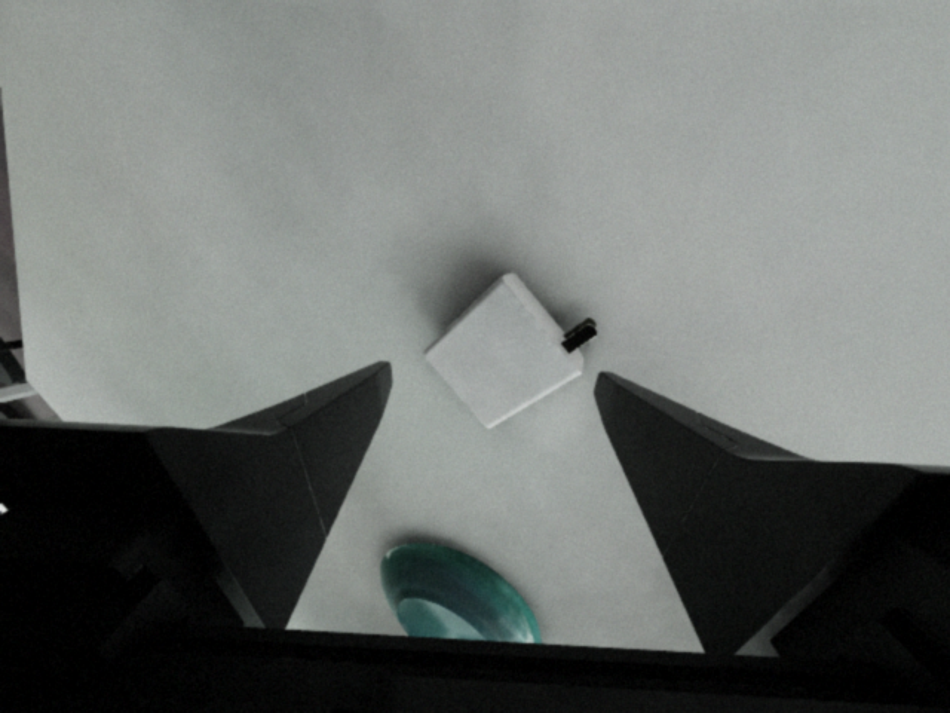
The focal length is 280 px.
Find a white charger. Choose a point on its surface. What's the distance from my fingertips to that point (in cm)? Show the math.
Where the fingertips would meet: at (493, 380), depth ~ 11.0 cm
White charger: at (521, 369), depth ~ 13.8 cm
Forward = object depth - fingertip depth = 13.8 - 11.0 = 2.8 cm
Right of the fingertips ~ 1.6 cm
Down from the fingertips ~ -0.3 cm
Distance = sqrt(forward**2 + right**2 + down**2) = sqrt(2.8**2 + 1.6**2 + (-0.3)**2) = 3.2 cm
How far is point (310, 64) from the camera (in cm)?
14.8
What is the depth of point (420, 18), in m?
0.124
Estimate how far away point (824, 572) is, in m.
0.043
